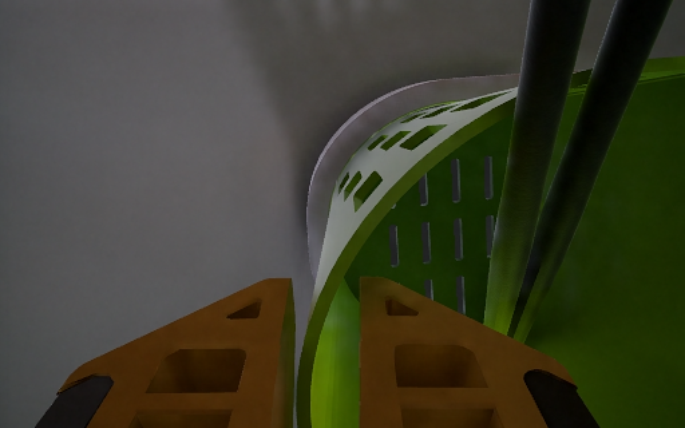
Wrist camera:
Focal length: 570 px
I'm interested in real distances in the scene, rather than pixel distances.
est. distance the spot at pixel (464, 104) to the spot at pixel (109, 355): 3.2 inches
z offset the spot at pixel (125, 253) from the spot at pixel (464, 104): 4.1 inches
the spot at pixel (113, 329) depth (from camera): 8.9 inches
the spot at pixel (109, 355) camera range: 2.9 inches
